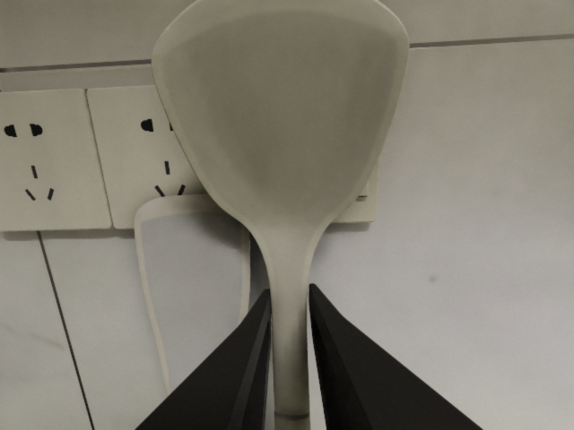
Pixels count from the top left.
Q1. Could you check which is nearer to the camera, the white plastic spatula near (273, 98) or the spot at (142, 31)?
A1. the white plastic spatula near (273, 98)

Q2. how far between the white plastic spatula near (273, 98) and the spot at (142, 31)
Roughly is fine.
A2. approx. 11 cm

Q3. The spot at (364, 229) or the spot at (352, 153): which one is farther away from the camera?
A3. the spot at (364, 229)

